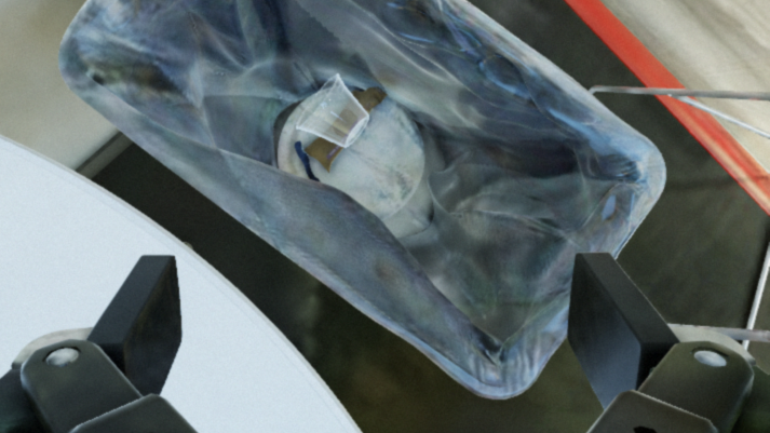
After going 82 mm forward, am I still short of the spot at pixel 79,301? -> Yes
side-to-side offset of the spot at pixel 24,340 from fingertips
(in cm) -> Left: 14.1 cm
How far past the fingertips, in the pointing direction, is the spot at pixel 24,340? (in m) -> 0.099 m
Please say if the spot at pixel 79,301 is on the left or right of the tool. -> Left
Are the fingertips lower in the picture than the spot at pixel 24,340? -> No
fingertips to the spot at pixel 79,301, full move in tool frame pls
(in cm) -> Left: 12.0 cm, down: 6.7 cm, forward: 10.7 cm
